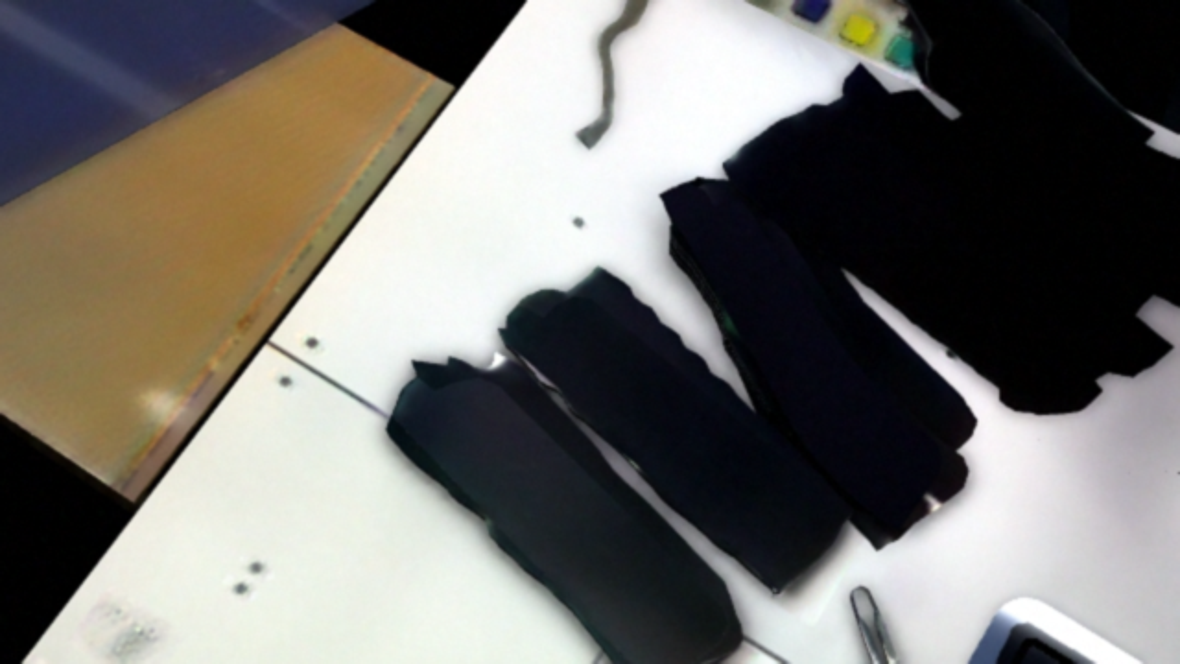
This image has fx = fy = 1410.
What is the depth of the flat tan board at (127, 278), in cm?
126.7
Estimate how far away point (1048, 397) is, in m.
1.15
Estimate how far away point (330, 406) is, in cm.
116.9
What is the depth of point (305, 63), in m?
1.31
